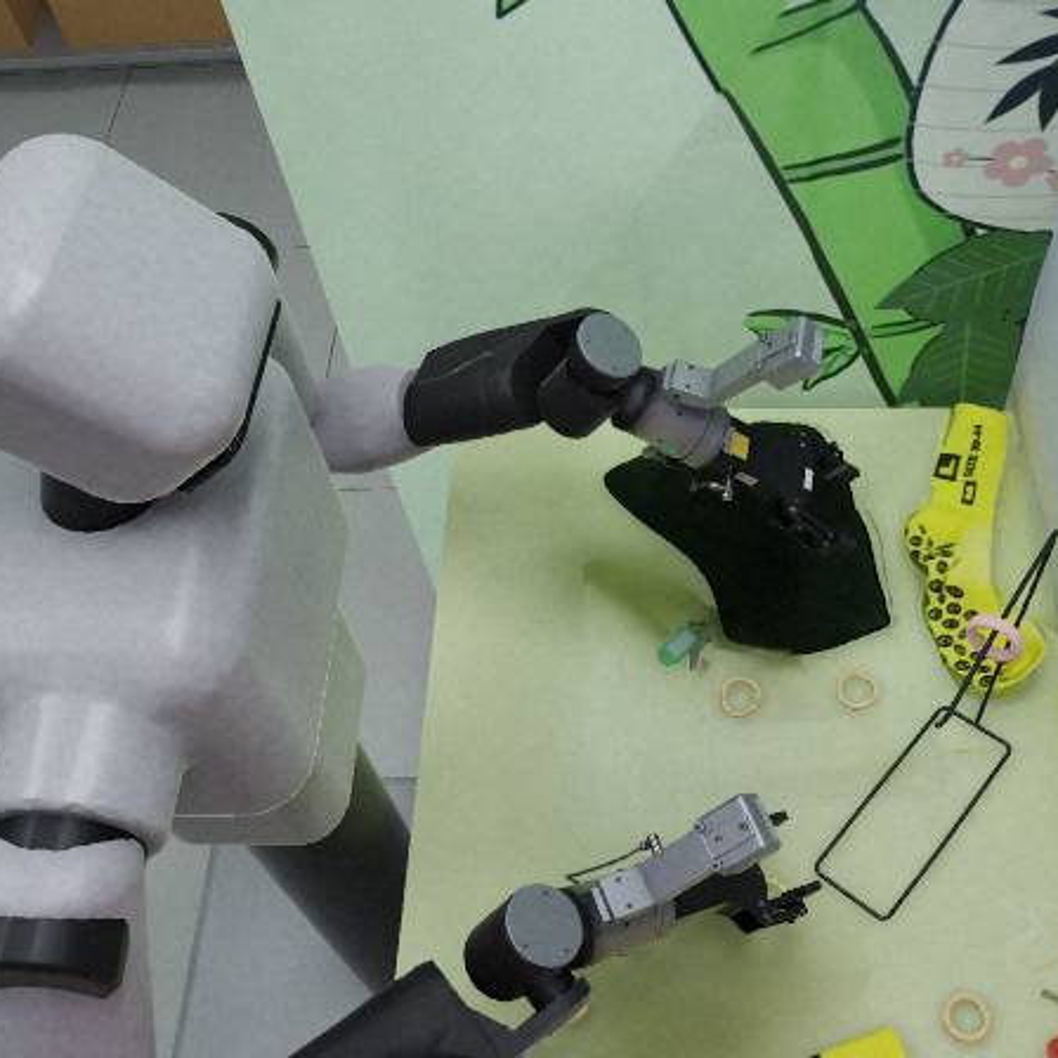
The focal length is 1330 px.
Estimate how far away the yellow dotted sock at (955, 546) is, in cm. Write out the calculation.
Physical span ≈ 8.0 cm
Endpoints: (906, 546), (991, 546)
Span in the image = 991 - 906 = 85 px
Distance from the camera = focal length * physical span / span in the image = 1330 * 8.0 / 85 = 125.2 cm
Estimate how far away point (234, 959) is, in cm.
162.4
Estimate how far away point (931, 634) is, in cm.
125.6
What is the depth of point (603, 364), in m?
1.035
